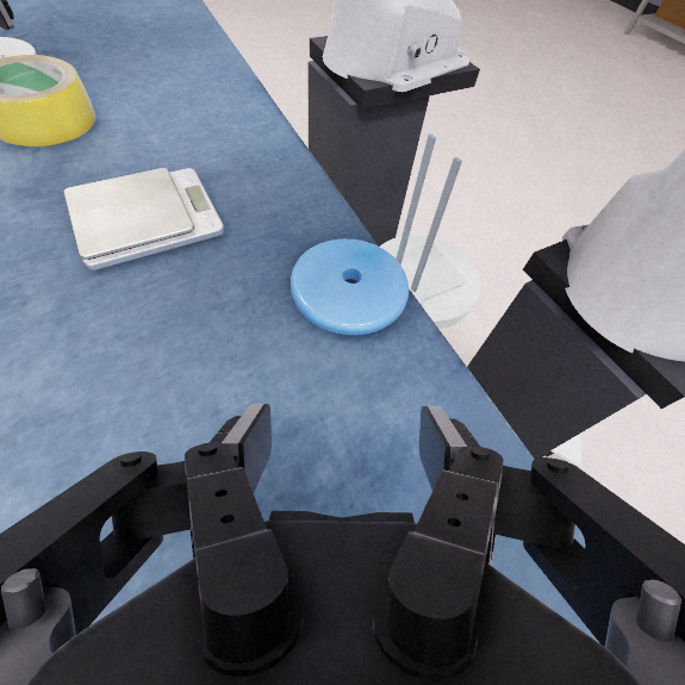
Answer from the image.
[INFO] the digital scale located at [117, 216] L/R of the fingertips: Left.
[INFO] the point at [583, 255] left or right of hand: Right.
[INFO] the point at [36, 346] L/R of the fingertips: Left.
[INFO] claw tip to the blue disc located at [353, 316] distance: 185mm.
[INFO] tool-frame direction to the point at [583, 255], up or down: Up.
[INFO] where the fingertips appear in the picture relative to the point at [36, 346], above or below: Below.
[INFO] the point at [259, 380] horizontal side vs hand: Left.
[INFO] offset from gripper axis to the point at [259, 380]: 69mm to the left / 26mm down.
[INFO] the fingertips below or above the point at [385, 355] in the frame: Below.
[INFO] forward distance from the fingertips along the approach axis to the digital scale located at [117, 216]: 235mm.
